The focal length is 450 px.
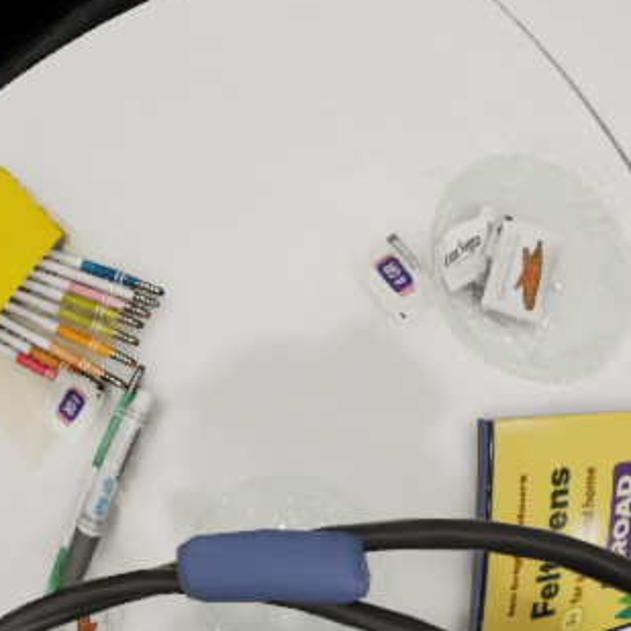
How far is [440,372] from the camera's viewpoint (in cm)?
25.4

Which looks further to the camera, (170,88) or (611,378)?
(170,88)

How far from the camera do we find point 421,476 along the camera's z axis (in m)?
0.24

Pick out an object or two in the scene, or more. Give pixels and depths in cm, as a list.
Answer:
- sugar packet (382, 268): 25.9 cm
- clear container (603, 293): 23.3 cm
- sweetener packet (466, 260): 25.4 cm
- slim green white pen (84, 493): 22.7 cm
- yellow rectangular block (15, 217): 25.6 cm

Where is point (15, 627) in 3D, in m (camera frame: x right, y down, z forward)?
(-0.053, 0.050, 0.052)

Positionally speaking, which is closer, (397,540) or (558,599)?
(397,540)

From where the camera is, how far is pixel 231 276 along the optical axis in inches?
10.27

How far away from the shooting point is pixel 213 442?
243 millimetres

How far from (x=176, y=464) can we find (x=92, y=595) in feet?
0.63

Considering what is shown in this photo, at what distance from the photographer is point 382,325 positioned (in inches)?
10.17

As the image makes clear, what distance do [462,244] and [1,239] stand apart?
0.29 metres

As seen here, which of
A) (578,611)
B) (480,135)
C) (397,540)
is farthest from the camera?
(480,135)

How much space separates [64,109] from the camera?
0.28m

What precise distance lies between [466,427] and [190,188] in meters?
0.22

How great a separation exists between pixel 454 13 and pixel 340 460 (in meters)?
0.36

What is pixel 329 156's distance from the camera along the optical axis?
27.8cm

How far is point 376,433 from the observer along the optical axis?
247 millimetres

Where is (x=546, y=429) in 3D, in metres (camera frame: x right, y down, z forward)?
(0.133, 0.059, 0.231)
